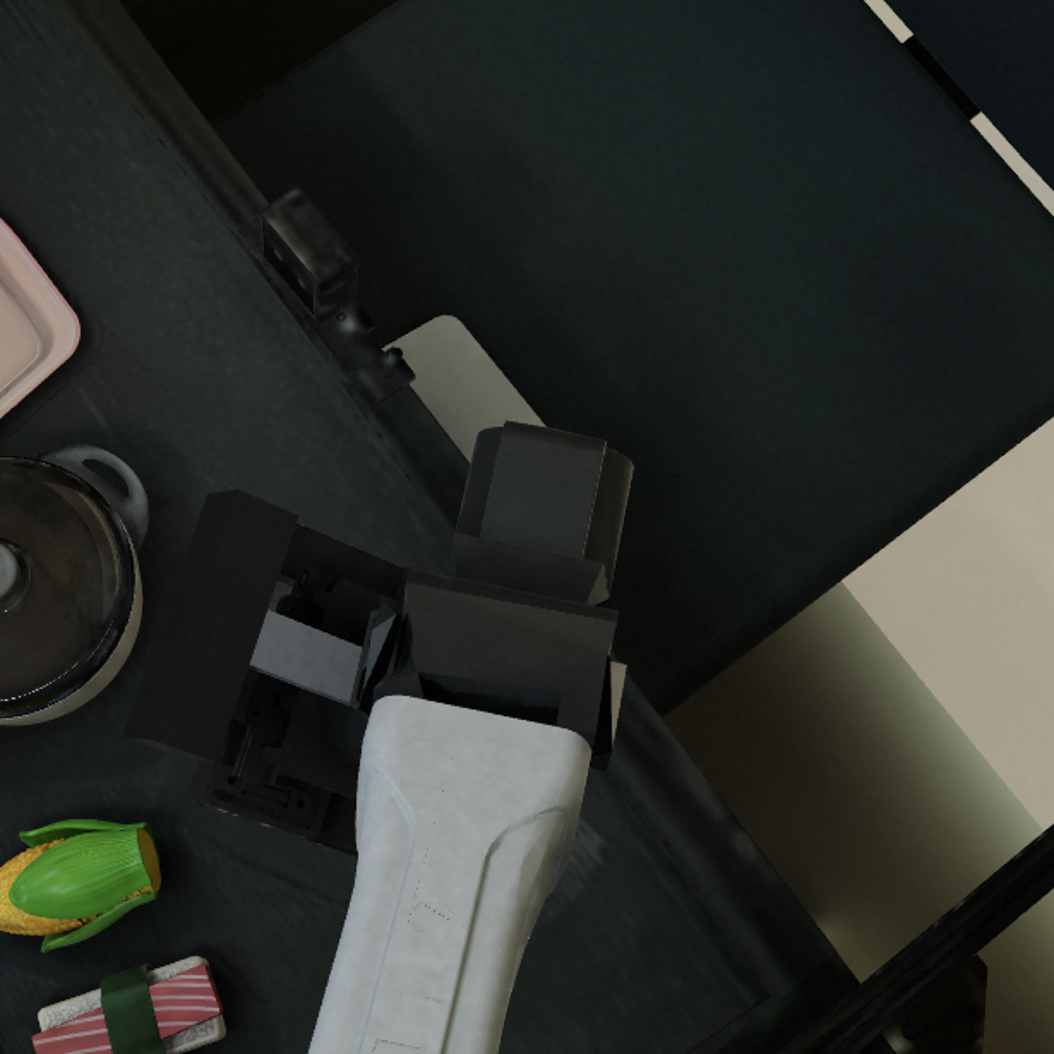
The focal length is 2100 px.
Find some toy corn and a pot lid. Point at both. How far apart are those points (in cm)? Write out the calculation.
Toy corn: pixel (72, 880), depth ≈ 88.4 cm
Pot lid: pixel (35, 597), depth ≈ 89.5 cm
Offset across the image ≈ 11.9 cm
Depth offset = 89.5 - 88.4 = 1.1 cm
Straight-line distance = √(offset across the image² + depth offset²) = √(11.9² + 1.1²) = 12.0 cm
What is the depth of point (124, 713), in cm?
95.1
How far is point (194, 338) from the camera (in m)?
1.006
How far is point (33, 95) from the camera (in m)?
1.040
